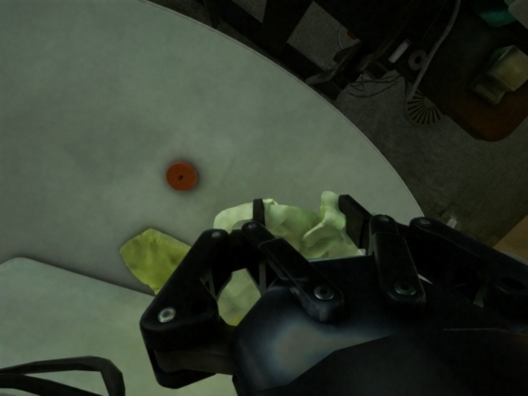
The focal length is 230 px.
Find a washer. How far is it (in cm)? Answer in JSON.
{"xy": [415, 54], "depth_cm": 25.0}
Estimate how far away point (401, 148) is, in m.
1.054
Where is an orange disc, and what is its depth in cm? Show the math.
Pixel: (177, 179)
Edge pixels: (171, 186), (191, 166)
Apparent span = √((191 - 171)² + (186 - 166)²) = 28 px
True span ≈ 3.8 cm
Depth = focal length · true span / apparent span = 230 · 3.8 / 28 = 31.2 cm
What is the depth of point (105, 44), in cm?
24.9
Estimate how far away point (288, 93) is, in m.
0.277
